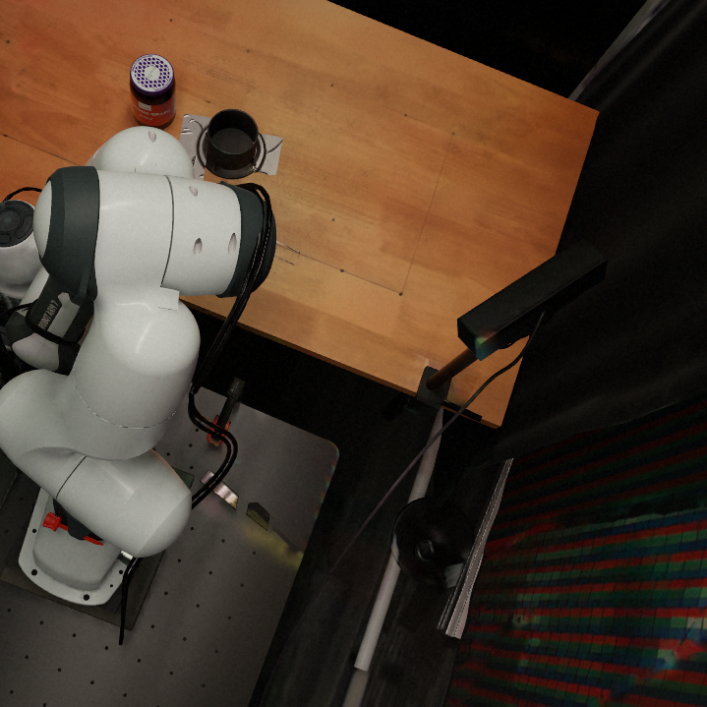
From the viewpoint of this photo, the black jar holder at pixel [211, 145] is 1.6m away.
In the real scene, the black jar holder at pixel [211, 145] and the surface at [412, 439] are separated by 1.1m, point to point.
Taking depth into account, the surface at [146, 582] and the surface at [250, 244] are 0.7m apart.
Between the surface at [146, 582] and the surface at [250, 244], the lens is nearest to the surface at [250, 244].
